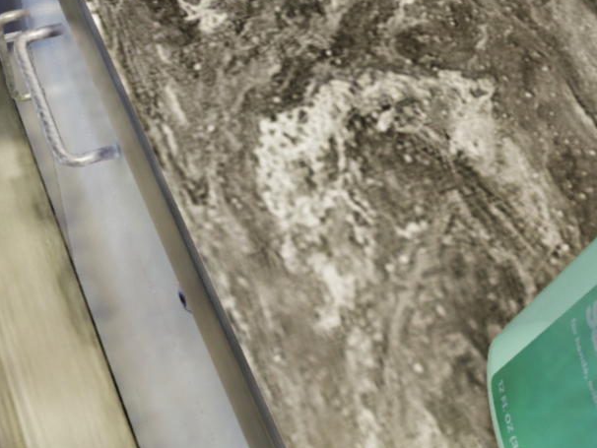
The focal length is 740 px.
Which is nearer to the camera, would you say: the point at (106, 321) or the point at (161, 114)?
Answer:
The point at (161, 114)
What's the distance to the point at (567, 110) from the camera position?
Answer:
Roughly 305 mm
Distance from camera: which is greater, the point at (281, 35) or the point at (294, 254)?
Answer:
The point at (281, 35)
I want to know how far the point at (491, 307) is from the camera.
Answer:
Roughly 252 mm
